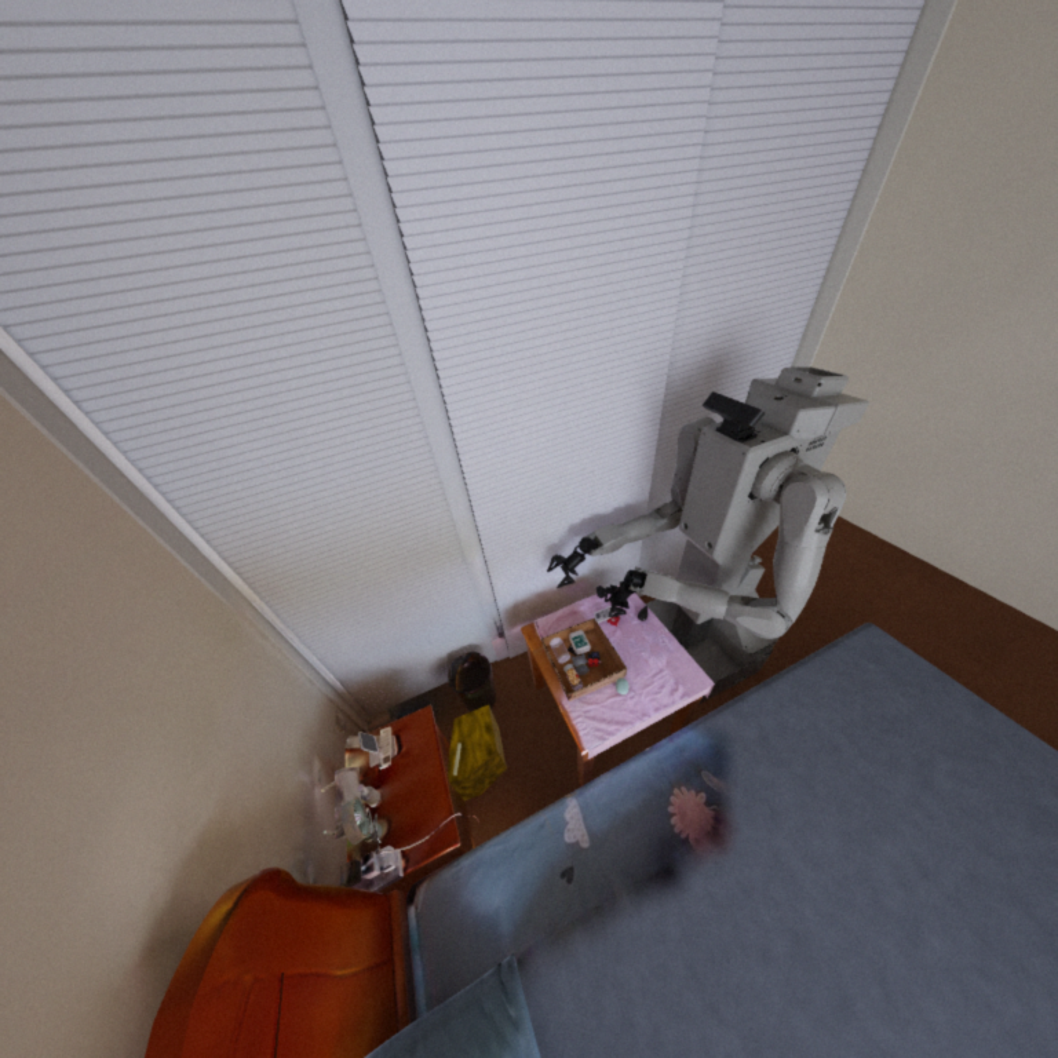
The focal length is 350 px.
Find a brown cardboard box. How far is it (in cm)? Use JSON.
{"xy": [591, 628], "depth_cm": 152.3}
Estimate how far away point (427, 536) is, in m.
1.352
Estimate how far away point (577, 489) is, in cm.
149.0
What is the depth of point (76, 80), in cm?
56.9
